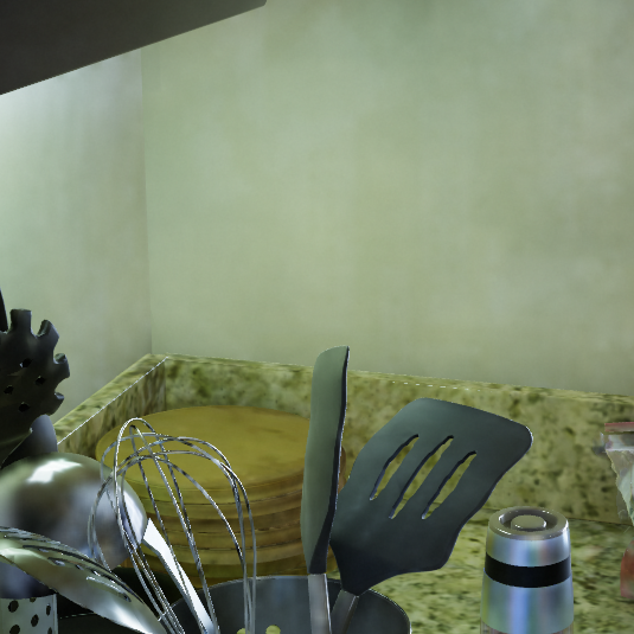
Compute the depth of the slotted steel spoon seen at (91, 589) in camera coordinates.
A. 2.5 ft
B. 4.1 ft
A. 2.5 ft

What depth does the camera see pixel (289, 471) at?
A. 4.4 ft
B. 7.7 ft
A. 4.4 ft

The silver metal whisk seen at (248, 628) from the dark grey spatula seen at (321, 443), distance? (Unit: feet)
0.3 ft.

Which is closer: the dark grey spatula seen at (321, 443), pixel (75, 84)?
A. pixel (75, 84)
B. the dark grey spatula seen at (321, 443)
B. the dark grey spatula seen at (321, 443)

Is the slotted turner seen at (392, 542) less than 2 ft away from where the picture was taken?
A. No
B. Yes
A. No

